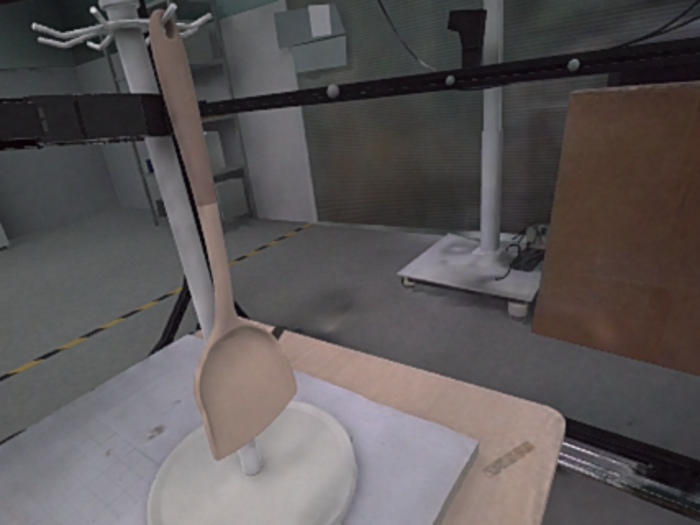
[INFO] range the beige spatula at pixel (227, 374) to the spot at pixel (522, 419): 35.0 cm
[INFO] the beige spatula at pixel (227, 374) depth value: 35.1 cm
[INFO] true distance the spot at pixel (133, 15) to the spot at pixel (145, 399): 48.2 cm
[INFO] the spot at pixel (420, 376) farther than the spot at pixel (133, 15) by: 31.7 cm
[INFO] the spot at pixel (371, 455) camera distance: 45.1 cm
